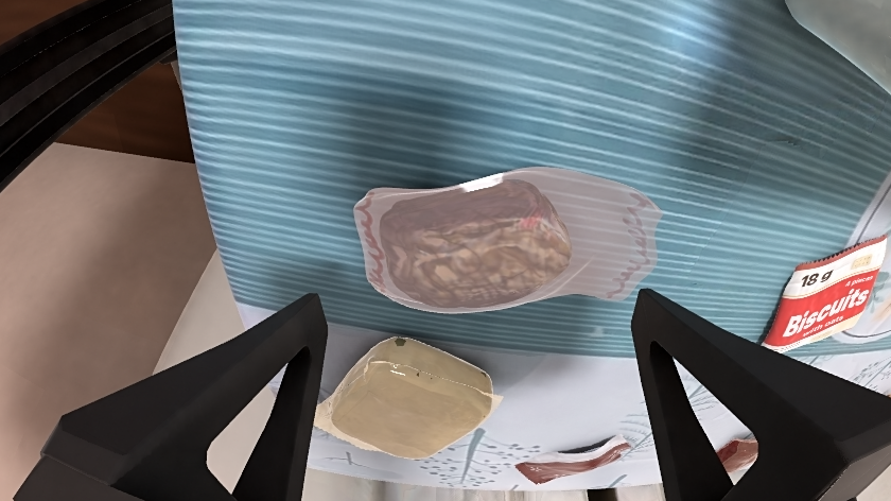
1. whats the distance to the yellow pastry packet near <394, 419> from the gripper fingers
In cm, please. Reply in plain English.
Straight-line range from the fingertips to the yellow pastry packet near <394, 419>: 9.8 centimeters.
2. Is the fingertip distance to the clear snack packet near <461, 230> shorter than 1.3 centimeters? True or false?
False
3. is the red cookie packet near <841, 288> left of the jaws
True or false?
False
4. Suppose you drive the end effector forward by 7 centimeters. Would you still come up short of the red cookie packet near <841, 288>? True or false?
False
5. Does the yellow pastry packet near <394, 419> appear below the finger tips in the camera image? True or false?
True.
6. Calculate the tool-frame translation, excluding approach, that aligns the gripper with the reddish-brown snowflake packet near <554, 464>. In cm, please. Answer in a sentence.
It's 5.2 centimeters to the right and 21.3 centimeters down in the gripper's frame.
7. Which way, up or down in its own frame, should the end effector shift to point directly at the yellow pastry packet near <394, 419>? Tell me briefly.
It's down.
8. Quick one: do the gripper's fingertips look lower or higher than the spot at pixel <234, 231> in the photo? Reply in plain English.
The gripper's fingertips are lower in the photo.
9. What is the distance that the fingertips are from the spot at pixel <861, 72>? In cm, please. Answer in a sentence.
The gap between the jaw tips and the spot at pixel <861, 72> is about 14.6 centimeters.
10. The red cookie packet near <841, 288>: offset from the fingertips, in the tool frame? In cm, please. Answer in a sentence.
It's 17.4 centimeters to the right, 3.4 centimeters down and 3.3 centimeters forward in the gripper's frame.
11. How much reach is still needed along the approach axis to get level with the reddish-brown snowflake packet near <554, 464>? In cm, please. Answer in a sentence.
The forward distance from the fingertips along the tool axis to the reddish-brown snowflake packet near <554, 464> is 6.6 centimeters.
